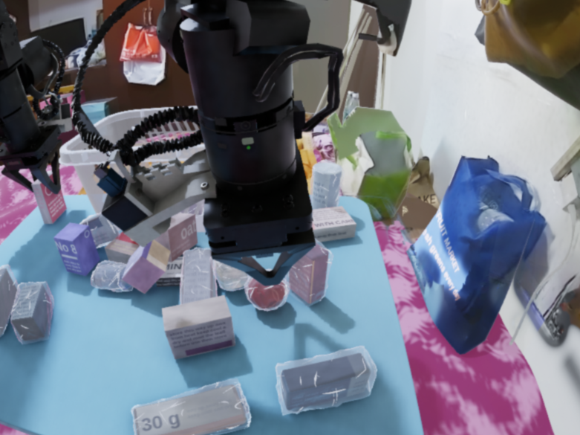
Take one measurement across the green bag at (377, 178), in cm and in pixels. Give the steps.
Physical size ≈ 32.9 cm
Edges: (364, 107), (386, 220)
Size in pixels = sqrt((386 - 364)^2 + (220 - 107)^2) = 115 px
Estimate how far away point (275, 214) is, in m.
0.203
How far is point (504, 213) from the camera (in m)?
0.593
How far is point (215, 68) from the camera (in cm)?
14.7
